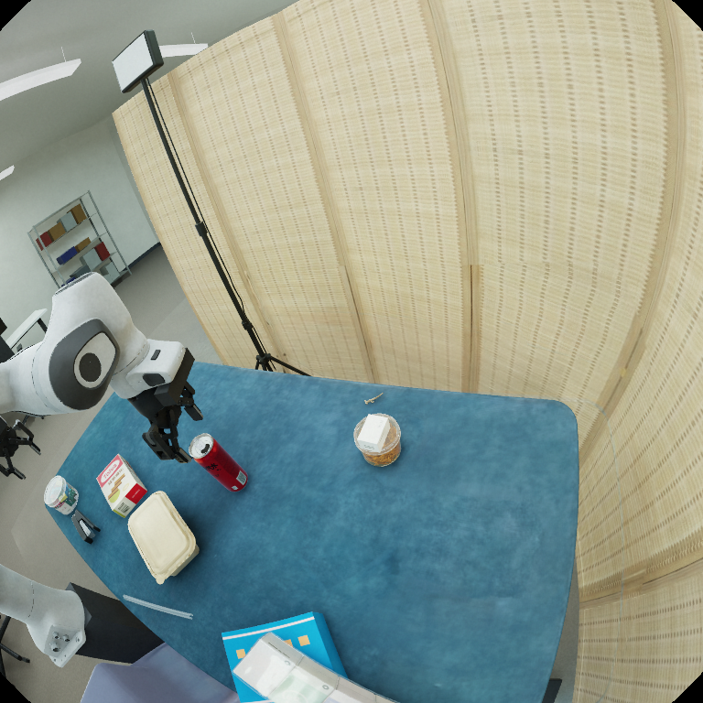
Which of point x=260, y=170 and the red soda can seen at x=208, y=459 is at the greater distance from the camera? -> point x=260, y=170
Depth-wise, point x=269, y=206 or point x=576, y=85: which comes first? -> point x=576, y=85
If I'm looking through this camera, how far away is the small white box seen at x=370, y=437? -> 0.541 metres
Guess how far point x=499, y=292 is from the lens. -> 0.881 metres
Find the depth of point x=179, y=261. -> 1.496 metres
